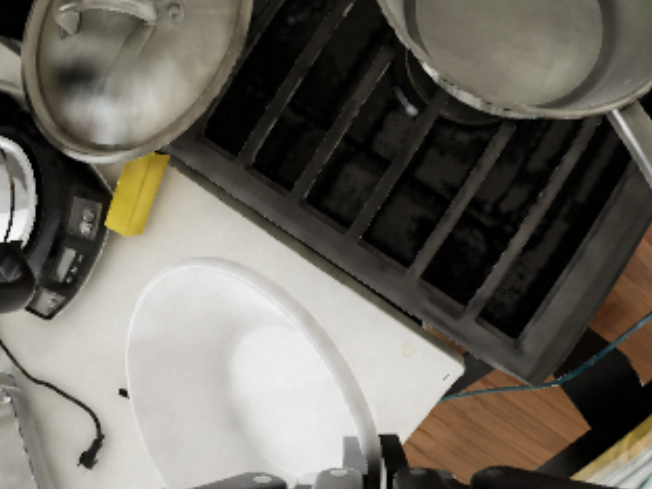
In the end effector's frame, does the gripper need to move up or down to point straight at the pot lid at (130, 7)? Go up.
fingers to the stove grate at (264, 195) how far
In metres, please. Roughly 0.244 metres.
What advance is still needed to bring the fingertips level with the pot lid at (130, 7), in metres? Looks like 0.069 metres.
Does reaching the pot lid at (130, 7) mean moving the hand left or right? Looks like left.
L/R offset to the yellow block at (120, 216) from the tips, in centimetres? 20.4 centimetres to the left.
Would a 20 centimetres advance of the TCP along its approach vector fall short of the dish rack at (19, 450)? yes
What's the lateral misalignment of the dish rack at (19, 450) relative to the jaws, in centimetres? It comes to 34.5 centimetres to the left.
